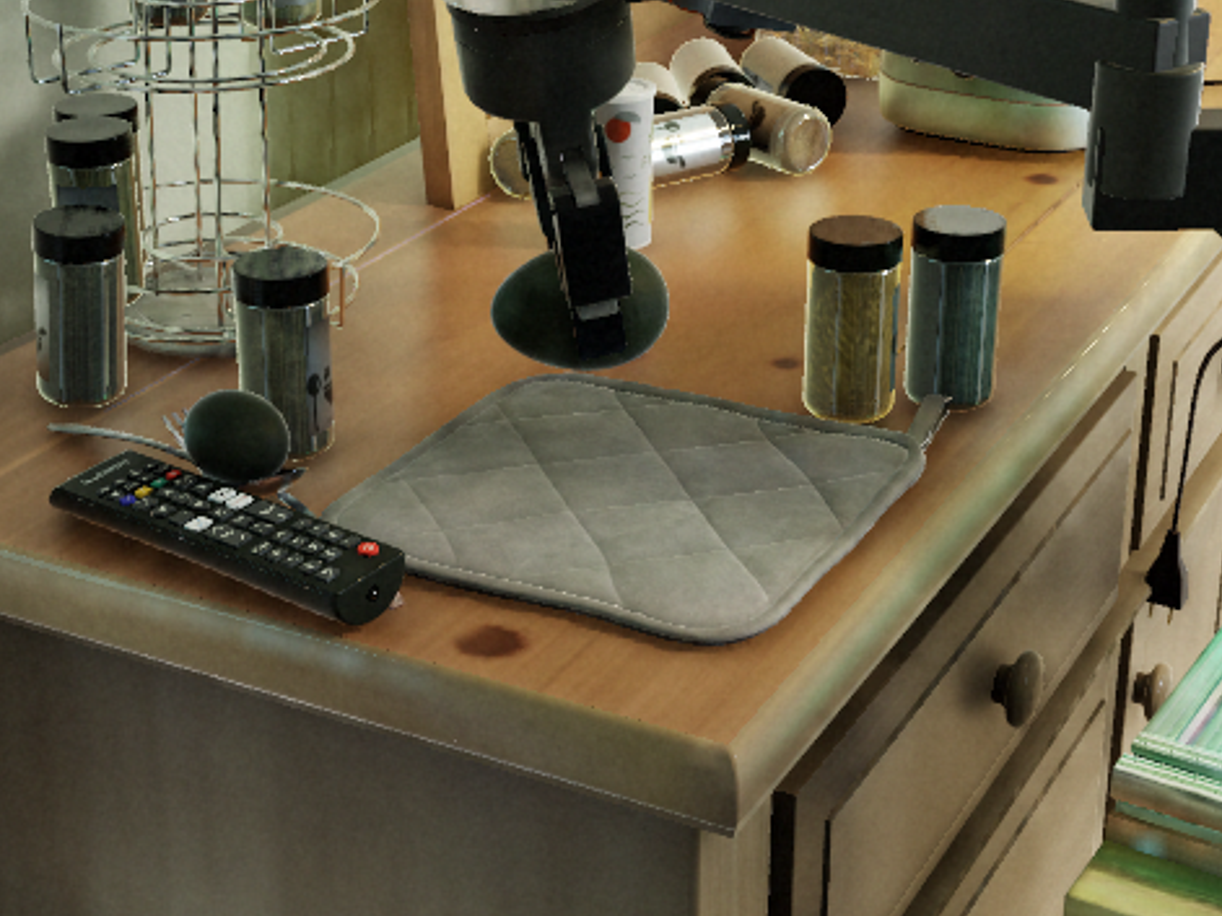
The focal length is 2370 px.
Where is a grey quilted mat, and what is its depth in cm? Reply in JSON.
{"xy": [491, 517], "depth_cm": 101.8}
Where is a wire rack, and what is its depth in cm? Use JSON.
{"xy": [201, 315], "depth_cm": 123.4}
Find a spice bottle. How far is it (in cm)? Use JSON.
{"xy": [865, 387], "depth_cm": 110.7}
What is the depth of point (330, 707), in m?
0.943
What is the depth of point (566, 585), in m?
0.961
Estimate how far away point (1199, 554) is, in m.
1.734
